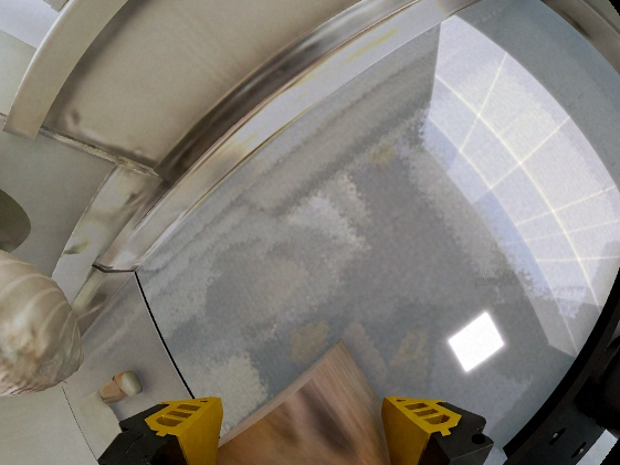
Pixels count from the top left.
[request] what's the real distance the spot at x=217, y=404 to the spot at x=442, y=429
(in inches) Tell me briefly.
[reply] Close to 4.4 inches.
[request] Say the depth of the spot at x=442, y=429. (in inches) Tell me briefly.
[reply] Maybe 2.9 inches.
[request] The spot at x=277, y=437 and the spot at x=73, y=268: which one is nearer to the camera? Tell me briefly.
[reply] The spot at x=277, y=437 is in front.
